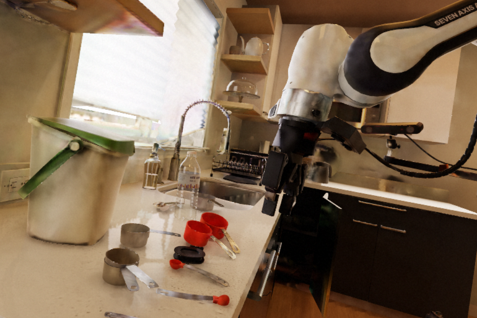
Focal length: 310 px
Question: Would a ruler show the white bucket at pixel (66, 165) as wider than 8 cm? True or false?
Answer: true

Question: dist the measuring spoon at pixel (173, 264) to the glass soap bottle at pixel (150, 164)? Answer in cm.
Answer: 70.5

Question: Okay, the glass dome at pixel (248, 85) versus the black round lid at pixel (194, 253): which one's closer to the camera?
Answer: black round lid

Question: How far is the black dish rack at pixel (248, 162) from the small steel measuring spoon at pixel (121, 316)? Answer in cm.
Answer: 190.5

